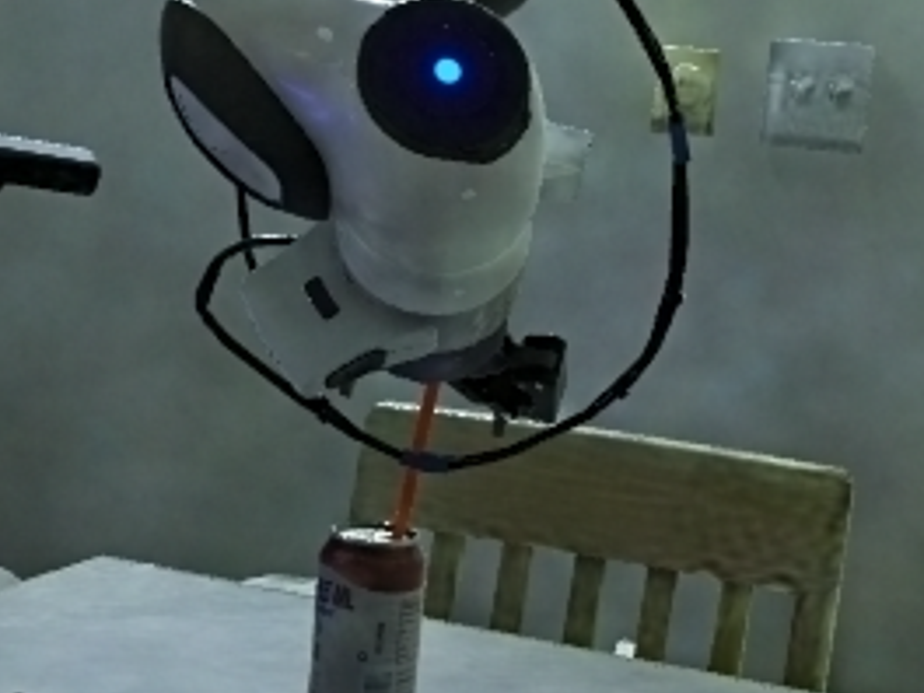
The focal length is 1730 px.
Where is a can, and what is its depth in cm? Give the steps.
Position in the image: (351, 565)
Opposite edges: (315, 625), (419, 634)
Apparent size = √((419 - 315)² + (634 - 625)²) = 104 px
Physical size ≈ 6.3 cm
Distance from the camera = focal length × physical size / apparent size = 1730 × 6.3 / 104 = 104.8 cm
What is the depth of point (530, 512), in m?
1.42
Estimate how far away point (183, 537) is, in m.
2.36
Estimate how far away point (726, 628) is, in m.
1.36
